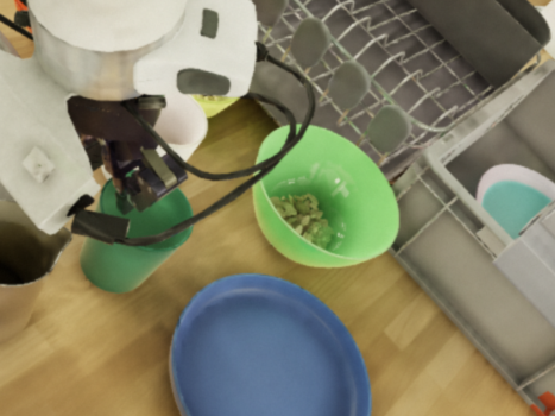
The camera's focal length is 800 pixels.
[INFO] closer to viewer the bright green bowl located at [327, 162] vs the blue dish located at [294, 361]: The blue dish
[INFO] distance from the blue dish located at [294, 361] to the grey dish rack located at [354, 79]: 28.3cm
[INFO] distance camera to the grey dish rack located at [354, 79]: 79.0cm
[INFO] the spot at pixel [355, 92] depth (from camera): 79.7cm
[INFO] distance from the spot at pixel [283, 250] to the bright green bowl located at [327, 162]: 12.8cm
[INFO] farther target (the spot at pixel [276, 360], the spot at pixel [149, 52]): The spot at pixel [276, 360]
[INFO] range to the spot at pixel [210, 108]: 79.5cm
